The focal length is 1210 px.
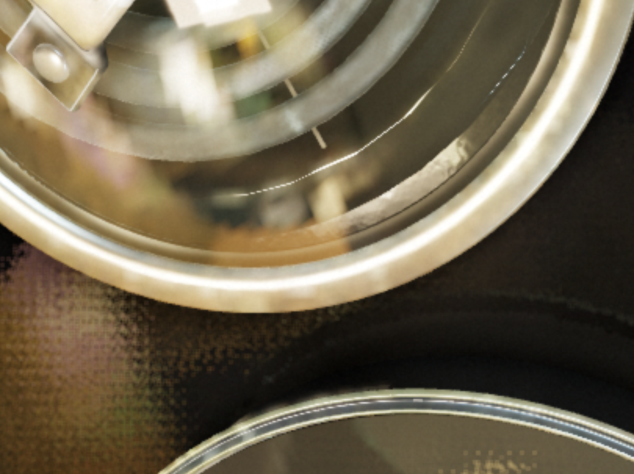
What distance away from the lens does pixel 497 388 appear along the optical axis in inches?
10.20

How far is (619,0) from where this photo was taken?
0.228m

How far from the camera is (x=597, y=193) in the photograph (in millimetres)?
257

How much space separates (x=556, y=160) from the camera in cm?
24.3

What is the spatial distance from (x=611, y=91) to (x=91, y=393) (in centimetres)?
15.2

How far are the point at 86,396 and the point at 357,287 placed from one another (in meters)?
0.089

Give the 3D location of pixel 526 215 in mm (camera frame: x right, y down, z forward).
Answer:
(46, -5, 263)

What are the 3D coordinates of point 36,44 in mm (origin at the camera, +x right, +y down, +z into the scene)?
(-57, -39, 250)

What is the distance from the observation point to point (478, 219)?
251 millimetres

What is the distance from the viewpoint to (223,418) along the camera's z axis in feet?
0.992

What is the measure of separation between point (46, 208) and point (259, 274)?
2.04 inches

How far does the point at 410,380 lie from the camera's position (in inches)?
10.52

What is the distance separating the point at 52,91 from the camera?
25.5 cm

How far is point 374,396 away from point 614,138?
7.4 cm

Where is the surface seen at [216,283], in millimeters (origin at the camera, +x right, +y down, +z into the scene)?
(-22, 11, 273)

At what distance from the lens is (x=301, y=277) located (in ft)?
0.876
